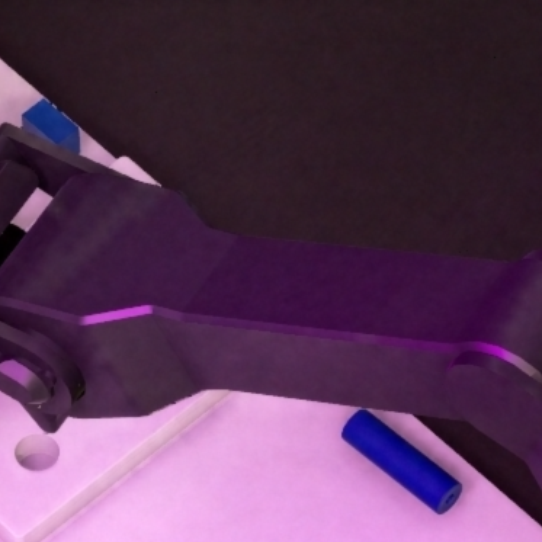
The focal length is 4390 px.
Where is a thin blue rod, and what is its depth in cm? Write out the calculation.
Pixel: (397, 454)
Endpoints: (348, 420), (454, 503)
Apparent size = sqrt((454 - 348)^2 + (503 - 420)^2) = 135 px
Real size ≈ 5.2 cm
Distance from the camera = focal length * real size / apparent size = 4390 * 5.2 / 135 = 169.1 cm
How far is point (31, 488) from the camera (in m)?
1.65
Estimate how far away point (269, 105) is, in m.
1.77
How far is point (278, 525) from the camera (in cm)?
165.1
